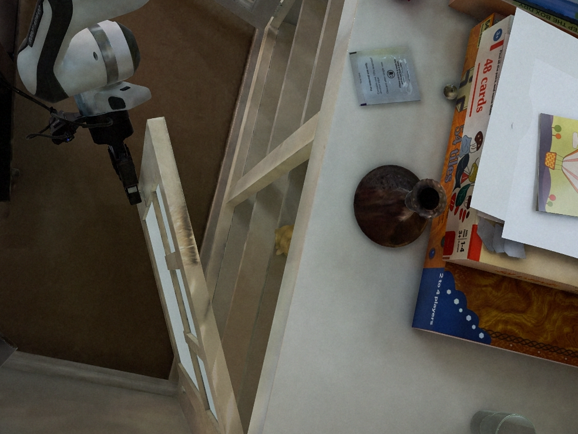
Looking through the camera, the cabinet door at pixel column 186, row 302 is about 92.7 centimeters away.
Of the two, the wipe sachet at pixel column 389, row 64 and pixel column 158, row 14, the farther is pixel column 158, row 14.
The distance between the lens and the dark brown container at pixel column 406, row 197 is 64.0 centimeters.
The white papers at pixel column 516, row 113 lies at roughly 61.1 centimeters from the camera.
